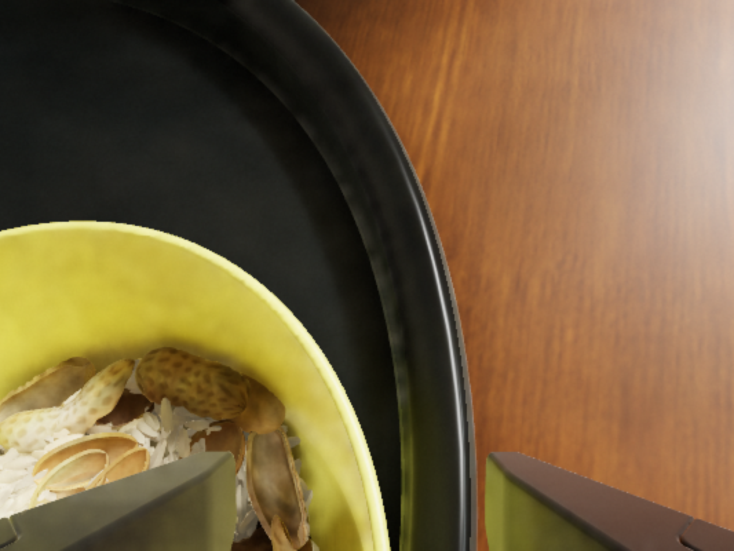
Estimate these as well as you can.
Straight-line distance, the spot at pixel (x=350, y=141) to the peanut shell at pixel (x=216, y=383)? (in millimeters)
57 mm.
Tell me the distance from the camera to the peanut shell at pixel (x=216, y=383). (in millimeters)
130 mm.
Give me the direct distance from the spot at pixel (x=305, y=4) to the spot at pixel (x=382, y=225). (in millimeters)
98 mm.
how far away is the spot at pixel (x=382, y=225) from the camera in this shot
(in millimeters)
141 mm.
When you look at this picture and think about how far things are from the camera, which would you say is nearer, the spot at pixel (x=619, y=108) or the spot at pixel (x=514, y=502)?
The spot at pixel (x=514, y=502).
Please determine whether the spot at pixel (x=305, y=4) is closer to the camera than the spot at pixel (x=350, y=141).
No.
Could you work out the distance between the spot at pixel (x=338, y=165) and the spot at pixel (x=514, y=502)? (in millimeters)
105 mm.
